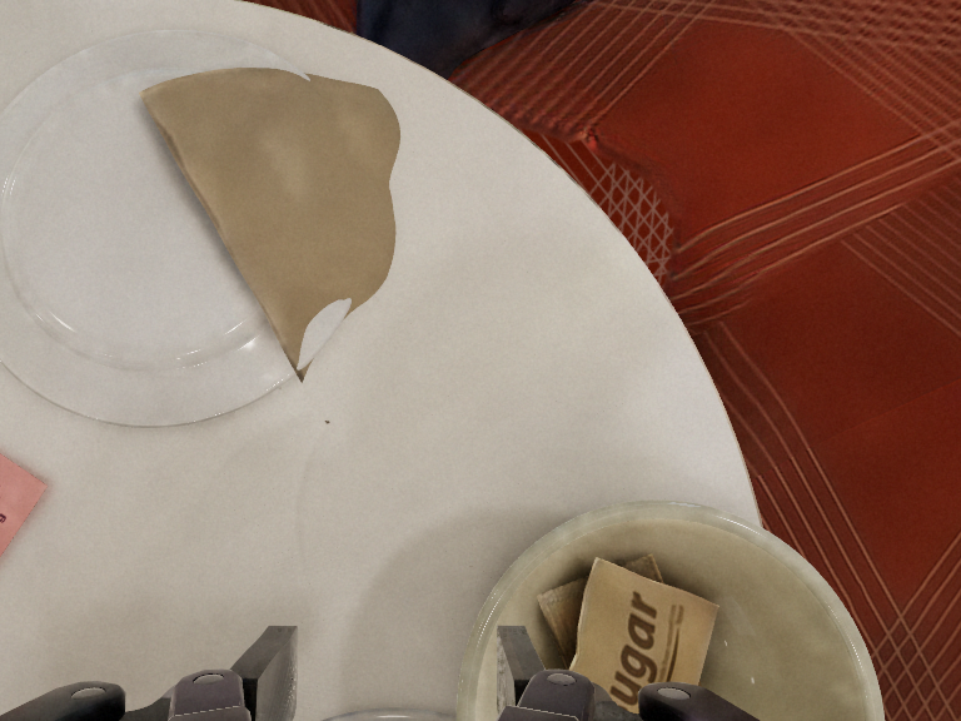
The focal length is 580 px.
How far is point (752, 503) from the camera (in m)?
0.25
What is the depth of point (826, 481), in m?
0.52
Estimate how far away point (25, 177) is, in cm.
26.0
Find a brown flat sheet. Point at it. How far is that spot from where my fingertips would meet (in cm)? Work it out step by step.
Where the fingertips would meet: pixel (397, 662), depth ≈ 15.3 cm
Brown flat sheet: pixel (320, 227), depth ≈ 25.8 cm
Ahead = object depth - fingertip depth = 25.8 - 15.3 = 10.5 cm
Right of the fingertips ≈ -4.0 cm
Down from the fingertips ≈ -13.8 cm
Total distance = √(ahead² + right² + down²) = √(10.5² + (-4.0)² + (-13.8)²) = 17.8 cm
